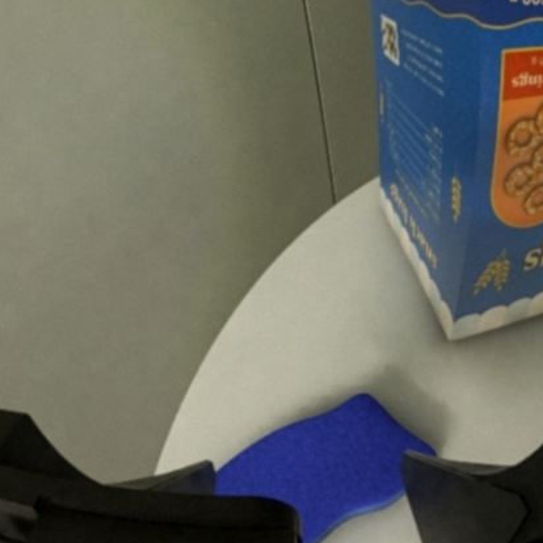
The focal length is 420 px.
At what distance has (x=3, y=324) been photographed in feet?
1.259

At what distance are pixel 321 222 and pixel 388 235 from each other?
66 mm

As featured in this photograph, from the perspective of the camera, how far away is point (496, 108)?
0.145 m

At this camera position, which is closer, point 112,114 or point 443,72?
point 443,72

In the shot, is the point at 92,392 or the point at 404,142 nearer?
the point at 404,142

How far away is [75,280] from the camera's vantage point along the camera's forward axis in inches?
17.49

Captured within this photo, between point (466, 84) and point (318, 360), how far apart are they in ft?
0.626

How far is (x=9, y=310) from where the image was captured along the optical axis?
387 millimetres

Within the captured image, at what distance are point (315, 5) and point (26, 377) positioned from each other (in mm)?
701

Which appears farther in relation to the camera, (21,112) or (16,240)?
(16,240)

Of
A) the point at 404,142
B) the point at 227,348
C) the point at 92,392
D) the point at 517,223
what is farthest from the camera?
the point at 92,392

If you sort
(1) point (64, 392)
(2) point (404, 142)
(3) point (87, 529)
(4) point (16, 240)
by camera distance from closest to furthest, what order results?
(3) point (87, 529) < (2) point (404, 142) < (4) point (16, 240) < (1) point (64, 392)

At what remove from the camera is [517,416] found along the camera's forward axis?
206 mm

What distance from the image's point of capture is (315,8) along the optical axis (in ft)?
2.004

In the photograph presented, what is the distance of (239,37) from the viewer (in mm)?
514

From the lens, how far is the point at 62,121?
373mm

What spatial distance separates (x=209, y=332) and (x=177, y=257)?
0.506ft

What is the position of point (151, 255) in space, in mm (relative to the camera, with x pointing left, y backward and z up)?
(154, -524, 20)

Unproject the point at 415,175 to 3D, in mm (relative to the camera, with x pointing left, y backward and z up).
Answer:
(-92, -252, 61)

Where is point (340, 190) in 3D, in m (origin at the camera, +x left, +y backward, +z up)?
(-0.143, -0.854, 0.168)

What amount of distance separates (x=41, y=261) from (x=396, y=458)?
1.276 ft

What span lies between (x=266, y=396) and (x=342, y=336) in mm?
67

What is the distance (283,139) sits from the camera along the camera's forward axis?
2.167 ft
